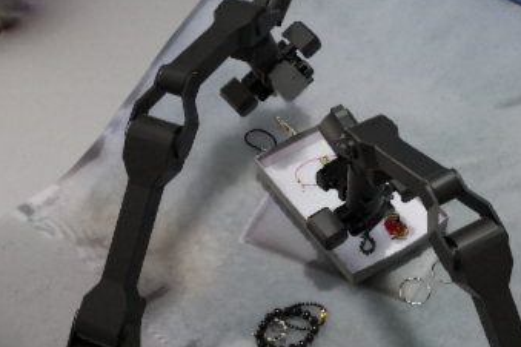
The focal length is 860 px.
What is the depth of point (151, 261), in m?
1.41
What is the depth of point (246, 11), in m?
1.27
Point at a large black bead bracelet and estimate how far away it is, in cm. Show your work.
Position in the image: (297, 312)
Endpoints: (255, 331), (317, 331)
Size in the image = 317 - 255 = 62 px
True size: about 9.4 cm
Distance = focal length * true size / size in the image = 860 * 9.4 / 62 = 130.4 cm
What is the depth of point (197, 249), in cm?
142.8
